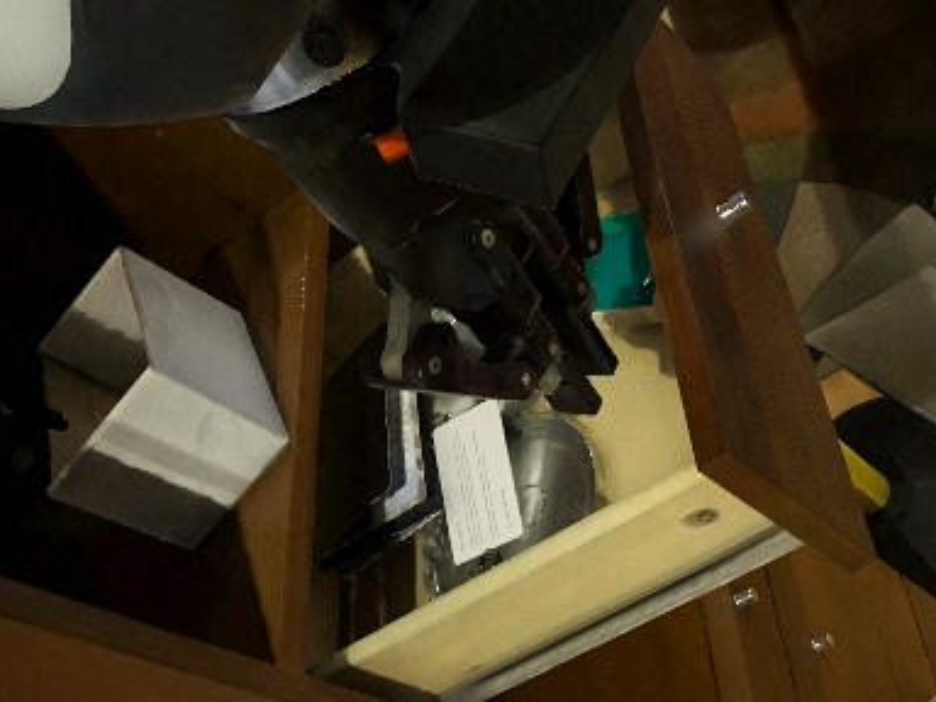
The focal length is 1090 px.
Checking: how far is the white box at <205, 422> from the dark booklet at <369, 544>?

Approx. 143 mm.

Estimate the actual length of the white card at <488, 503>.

Approx. 83 mm.

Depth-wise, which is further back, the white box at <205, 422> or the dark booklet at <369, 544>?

The dark booklet.

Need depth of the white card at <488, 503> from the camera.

Approx. 622 mm.

